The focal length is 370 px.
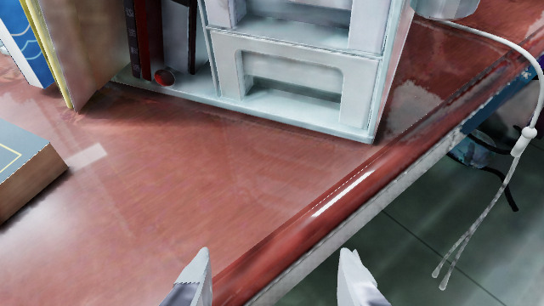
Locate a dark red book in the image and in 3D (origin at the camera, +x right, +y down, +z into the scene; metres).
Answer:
(146, 36), at (-0.091, -0.085, 0.268)

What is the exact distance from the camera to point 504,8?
37.7 cm

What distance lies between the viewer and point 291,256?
206mm

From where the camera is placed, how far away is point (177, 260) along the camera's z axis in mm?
202

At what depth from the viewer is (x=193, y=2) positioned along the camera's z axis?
255mm

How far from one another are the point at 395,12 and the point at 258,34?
8.4 cm

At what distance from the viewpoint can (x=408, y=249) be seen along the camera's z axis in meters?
1.031

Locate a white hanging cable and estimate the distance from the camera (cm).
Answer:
[525,139], 35.0 cm

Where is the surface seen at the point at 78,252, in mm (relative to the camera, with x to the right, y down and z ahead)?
(-110, 56, 208)

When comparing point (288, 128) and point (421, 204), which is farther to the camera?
point (421, 204)

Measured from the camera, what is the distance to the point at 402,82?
0.301m

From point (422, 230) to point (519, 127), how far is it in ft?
1.653

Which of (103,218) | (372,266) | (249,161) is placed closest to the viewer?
(103,218)

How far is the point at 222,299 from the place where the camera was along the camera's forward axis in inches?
7.40

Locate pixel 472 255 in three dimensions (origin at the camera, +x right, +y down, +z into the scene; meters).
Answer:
(0.550, 0.281, 1.011)

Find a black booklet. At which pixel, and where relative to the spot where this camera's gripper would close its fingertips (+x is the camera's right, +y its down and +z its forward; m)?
(134, 49), offset (-0.106, -0.115, 0.172)

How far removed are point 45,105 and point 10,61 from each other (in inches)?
3.67

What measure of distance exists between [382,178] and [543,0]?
0.313m

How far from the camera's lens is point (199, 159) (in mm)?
253

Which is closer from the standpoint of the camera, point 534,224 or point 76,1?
point 76,1
